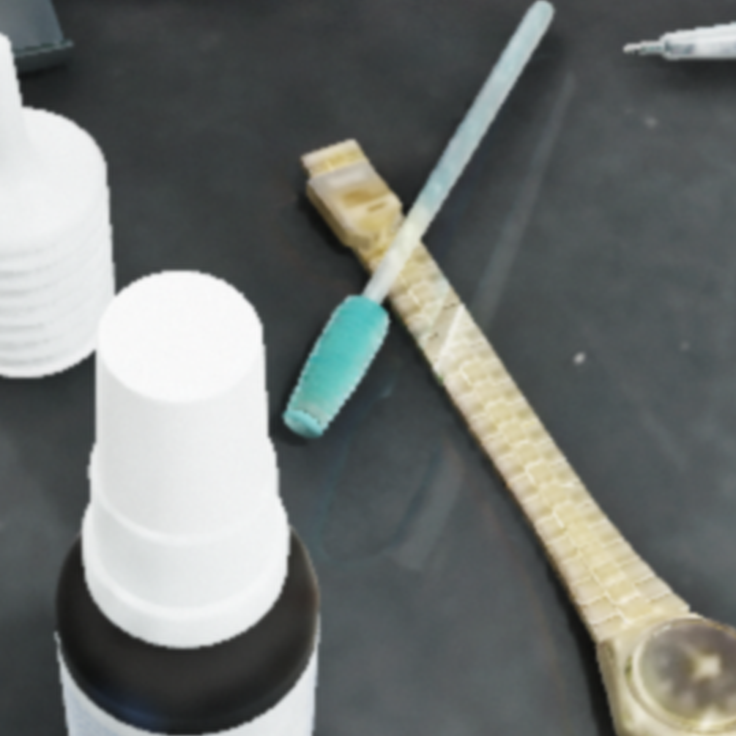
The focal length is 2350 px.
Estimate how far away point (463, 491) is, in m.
0.371
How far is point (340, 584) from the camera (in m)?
0.360
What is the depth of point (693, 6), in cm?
43.4
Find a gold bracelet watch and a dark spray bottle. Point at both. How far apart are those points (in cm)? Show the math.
Gold bracelet watch: at (666, 707), depth ≈ 34.1 cm
Dark spray bottle: at (217, 614), depth ≈ 28.2 cm
Offset across the image ≈ 6.2 cm
Depth offset = 34.1 − 28.2 = 5.9 cm
Total distance = √(offset across the image² + depth offset²) = √(6.2² + 5.9²) = 8.6 cm
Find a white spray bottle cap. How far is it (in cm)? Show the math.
Pixel: (209, 354)
Edges: (183, 271), (183, 535)
Apparent size = 535 − 271 = 264 px
Actual size ≈ 3.1 cm
Depth = focal length × actual size ÷ apparent size = 2350 × 3.1 ÷ 264 = 27.6 cm
